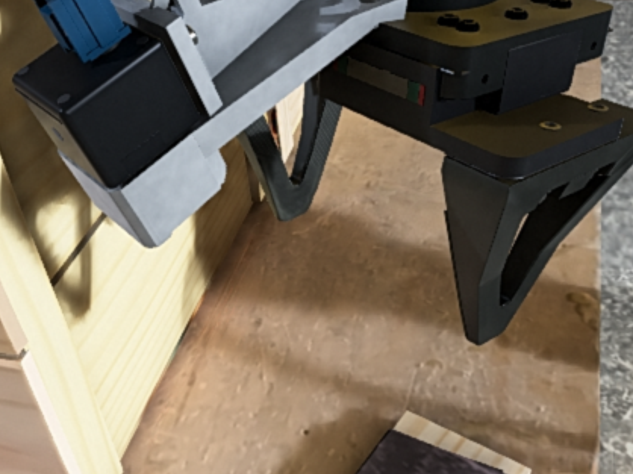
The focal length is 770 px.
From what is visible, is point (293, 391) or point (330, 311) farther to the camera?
point (330, 311)

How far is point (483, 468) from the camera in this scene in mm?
355

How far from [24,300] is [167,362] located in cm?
16.0

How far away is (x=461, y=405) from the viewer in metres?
0.404

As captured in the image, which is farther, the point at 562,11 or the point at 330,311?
the point at 330,311

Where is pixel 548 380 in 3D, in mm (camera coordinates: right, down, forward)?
(121, 75, 413)

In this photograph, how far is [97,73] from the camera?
167 mm

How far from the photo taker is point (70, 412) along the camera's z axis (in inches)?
12.79

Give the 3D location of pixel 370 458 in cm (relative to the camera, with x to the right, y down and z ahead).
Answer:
(2.5, 10.4, 36.6)

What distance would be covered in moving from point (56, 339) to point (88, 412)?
48 mm

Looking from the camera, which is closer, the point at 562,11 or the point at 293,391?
the point at 562,11

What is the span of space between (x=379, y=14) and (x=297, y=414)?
260 millimetres

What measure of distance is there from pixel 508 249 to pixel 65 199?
0.633ft

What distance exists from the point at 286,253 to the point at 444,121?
0.325m

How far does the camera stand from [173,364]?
1.446ft

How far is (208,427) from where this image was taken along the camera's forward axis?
403mm

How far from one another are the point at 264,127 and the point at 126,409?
7.32 inches

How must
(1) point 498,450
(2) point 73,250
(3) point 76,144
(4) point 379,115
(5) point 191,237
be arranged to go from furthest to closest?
(5) point 191,237 > (1) point 498,450 > (2) point 73,250 > (4) point 379,115 > (3) point 76,144

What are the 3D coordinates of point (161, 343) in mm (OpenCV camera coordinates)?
(-86, 59, 426)

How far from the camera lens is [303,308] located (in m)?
0.470

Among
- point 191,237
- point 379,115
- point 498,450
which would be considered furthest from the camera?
point 191,237

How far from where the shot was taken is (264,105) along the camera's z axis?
19.1 centimetres

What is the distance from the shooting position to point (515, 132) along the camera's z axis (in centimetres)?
19.1
